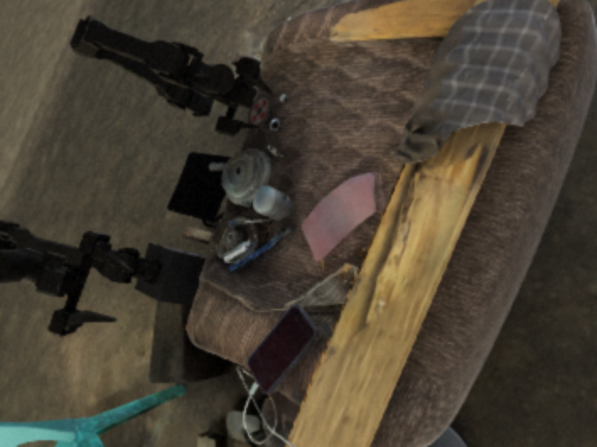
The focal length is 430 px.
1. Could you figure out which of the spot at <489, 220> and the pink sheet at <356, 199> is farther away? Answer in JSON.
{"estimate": "pink sheet at <356, 199>"}
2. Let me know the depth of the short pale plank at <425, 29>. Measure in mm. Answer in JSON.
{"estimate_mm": 751}
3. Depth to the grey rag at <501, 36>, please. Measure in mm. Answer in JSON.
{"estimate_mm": 614}
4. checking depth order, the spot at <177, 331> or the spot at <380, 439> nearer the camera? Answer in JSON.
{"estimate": "spot at <380, 439>"}
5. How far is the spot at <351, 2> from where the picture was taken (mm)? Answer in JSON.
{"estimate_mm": 947}
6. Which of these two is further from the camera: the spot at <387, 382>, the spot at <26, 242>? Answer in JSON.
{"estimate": "spot at <26, 242>"}
